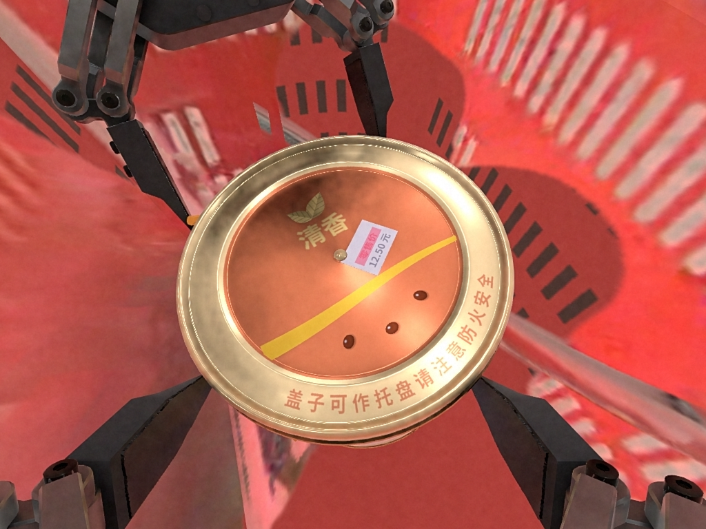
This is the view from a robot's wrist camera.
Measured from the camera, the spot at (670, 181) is 6 inches away.
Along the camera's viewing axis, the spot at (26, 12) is 8 inches out.
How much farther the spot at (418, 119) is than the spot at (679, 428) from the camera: 7 inches.
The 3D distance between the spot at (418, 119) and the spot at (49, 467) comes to 14 inches.
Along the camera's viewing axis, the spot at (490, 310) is 5 inches out.
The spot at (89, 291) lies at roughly 7 inches from the camera.
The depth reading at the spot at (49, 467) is 3 inches.
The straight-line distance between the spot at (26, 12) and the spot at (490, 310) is 11 inches.
